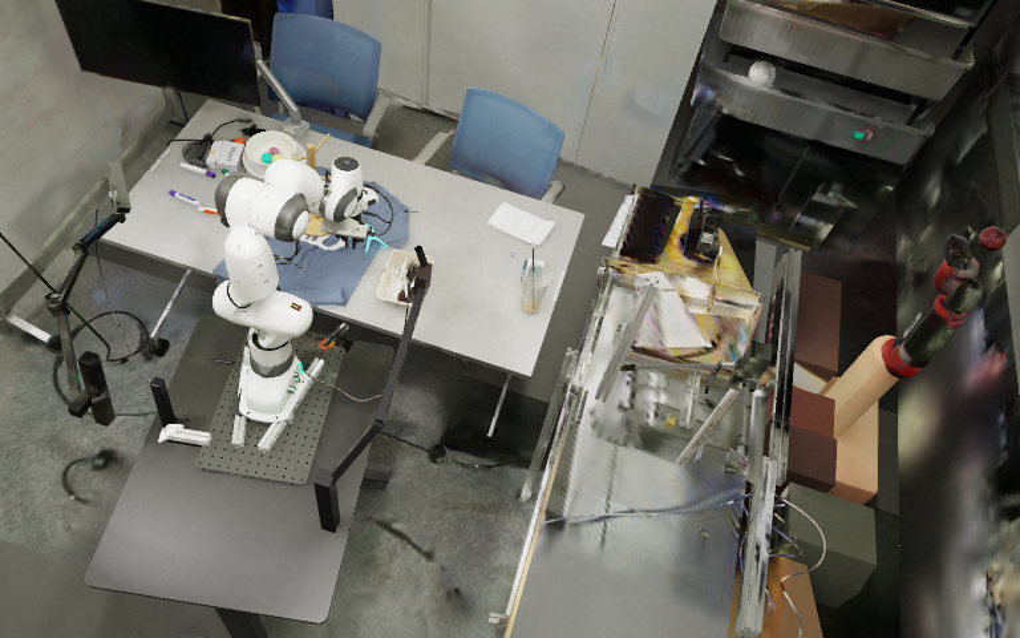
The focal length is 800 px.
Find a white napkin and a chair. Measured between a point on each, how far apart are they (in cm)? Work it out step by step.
White napkin: pixel (527, 225), depth: about 292.5 cm
Chair: pixel (521, 142), depth: about 315.8 cm
Difference in the image plane: about 35.4 cm
Depth difference = 315.8 - 292.5 = 23.3 cm
Total distance = sqrt(difference in the image plane^2 + depth difference^2) = sqrt(35.4^2 + 23.3^2) = 42.4 cm
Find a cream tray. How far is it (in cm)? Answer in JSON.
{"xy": [400, 258], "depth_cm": 273.6}
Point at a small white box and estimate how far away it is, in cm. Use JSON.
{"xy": [234, 153], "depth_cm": 290.5}
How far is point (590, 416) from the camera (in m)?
2.50
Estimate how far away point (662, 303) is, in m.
2.68
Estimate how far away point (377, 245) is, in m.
2.77
